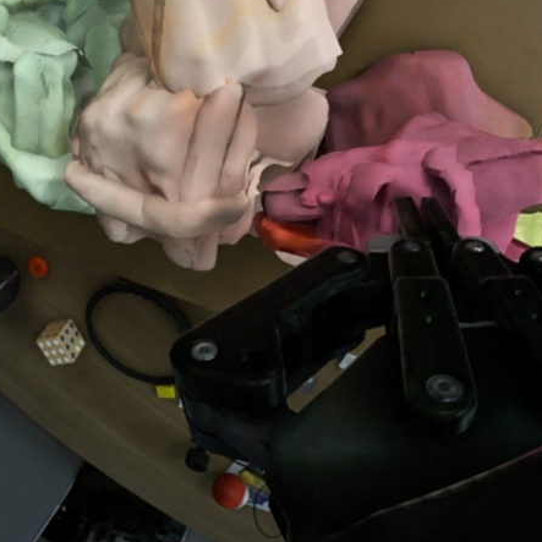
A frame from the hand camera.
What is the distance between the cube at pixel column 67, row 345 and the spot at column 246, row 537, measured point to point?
About 705 millimetres

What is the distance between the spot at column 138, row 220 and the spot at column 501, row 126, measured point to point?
About 231 millimetres

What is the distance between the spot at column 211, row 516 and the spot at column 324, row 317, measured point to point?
About 1109 millimetres

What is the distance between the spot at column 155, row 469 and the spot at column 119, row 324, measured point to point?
About 404 millimetres

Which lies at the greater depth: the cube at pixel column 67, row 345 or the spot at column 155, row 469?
The spot at column 155, row 469

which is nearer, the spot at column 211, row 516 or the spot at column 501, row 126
The spot at column 501, row 126

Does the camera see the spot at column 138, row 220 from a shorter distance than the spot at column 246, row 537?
Yes

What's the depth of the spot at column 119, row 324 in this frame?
About 770 millimetres

